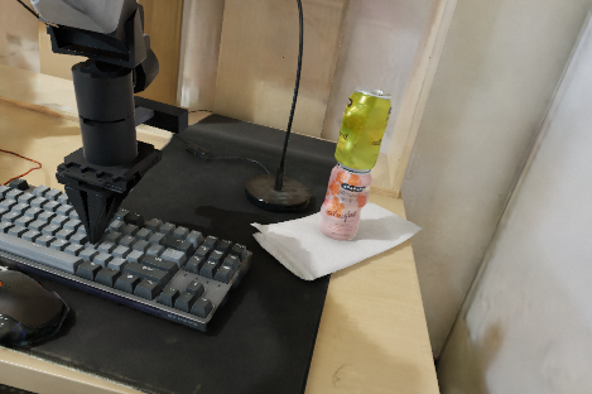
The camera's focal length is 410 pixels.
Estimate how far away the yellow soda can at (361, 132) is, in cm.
61.5
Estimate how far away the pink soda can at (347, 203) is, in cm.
63.7
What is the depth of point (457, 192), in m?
1.161
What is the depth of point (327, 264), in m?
0.589
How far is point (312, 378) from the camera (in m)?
0.420
